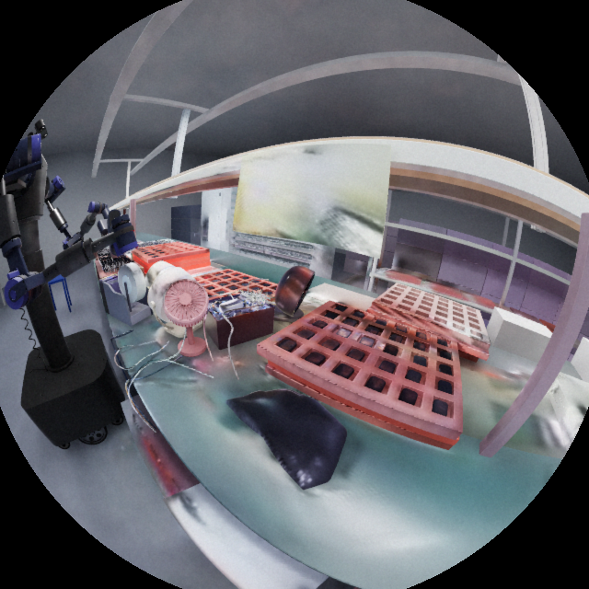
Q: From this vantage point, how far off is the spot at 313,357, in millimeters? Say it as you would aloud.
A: four hundred forty millimetres
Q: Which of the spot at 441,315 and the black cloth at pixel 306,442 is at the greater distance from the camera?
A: the spot at 441,315
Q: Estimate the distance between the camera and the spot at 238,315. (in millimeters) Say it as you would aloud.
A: five hundred forty millimetres
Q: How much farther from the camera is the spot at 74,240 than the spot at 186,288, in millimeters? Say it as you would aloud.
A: three hundred eight millimetres
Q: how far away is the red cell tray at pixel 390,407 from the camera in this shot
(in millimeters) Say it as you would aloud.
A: three hundred eleven millimetres
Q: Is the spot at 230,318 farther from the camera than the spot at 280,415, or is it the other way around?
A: the spot at 230,318
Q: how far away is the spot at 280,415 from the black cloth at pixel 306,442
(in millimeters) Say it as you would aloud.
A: sixty-seven millimetres
